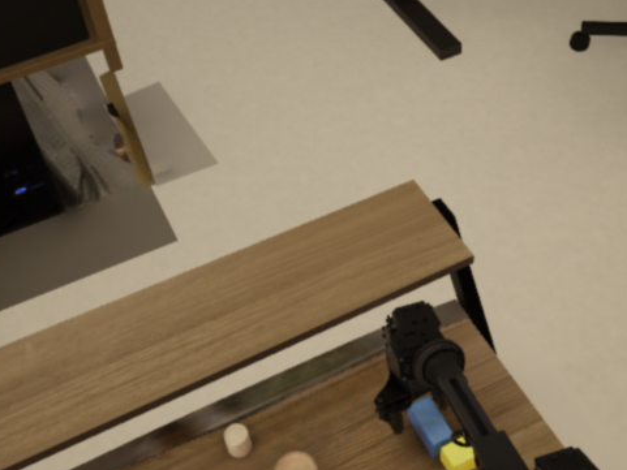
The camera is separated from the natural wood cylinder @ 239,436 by 107.7 centimetres.
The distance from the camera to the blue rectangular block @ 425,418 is 107.3 centimetres.
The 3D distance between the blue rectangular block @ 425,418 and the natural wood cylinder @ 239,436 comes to 21.9 centimetres.
